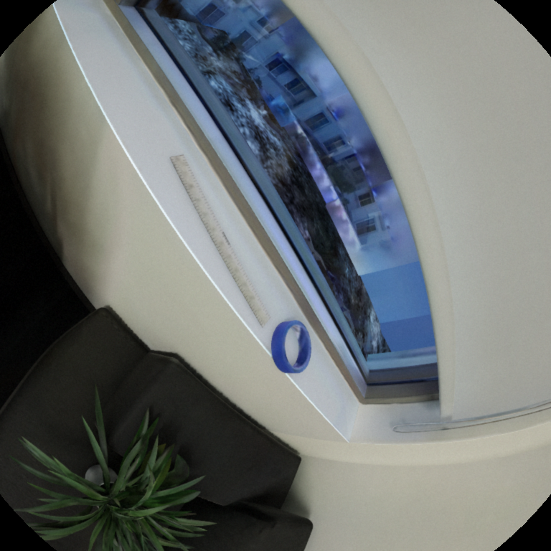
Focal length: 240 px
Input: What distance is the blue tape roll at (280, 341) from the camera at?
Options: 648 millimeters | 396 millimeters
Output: 396 millimeters
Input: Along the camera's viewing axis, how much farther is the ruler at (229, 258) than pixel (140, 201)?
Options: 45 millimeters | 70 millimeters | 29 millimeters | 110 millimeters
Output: 70 millimeters
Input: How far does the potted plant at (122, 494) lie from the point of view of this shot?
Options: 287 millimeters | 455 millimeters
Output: 287 millimeters
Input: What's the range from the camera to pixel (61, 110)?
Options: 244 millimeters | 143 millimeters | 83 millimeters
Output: 244 millimeters
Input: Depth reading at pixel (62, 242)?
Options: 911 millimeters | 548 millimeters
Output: 548 millimeters
